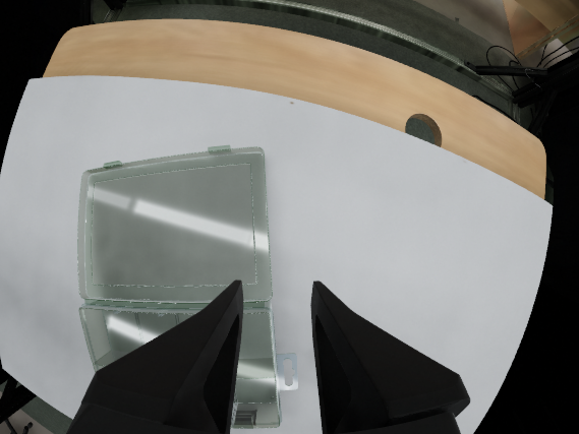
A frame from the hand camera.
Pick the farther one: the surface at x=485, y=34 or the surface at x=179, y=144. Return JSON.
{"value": "surface at x=485, y=34"}

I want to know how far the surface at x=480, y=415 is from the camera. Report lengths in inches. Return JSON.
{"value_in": 10.3}

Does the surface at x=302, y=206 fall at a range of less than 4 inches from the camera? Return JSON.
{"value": false}

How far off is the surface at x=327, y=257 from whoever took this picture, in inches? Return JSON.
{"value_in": 9.8}

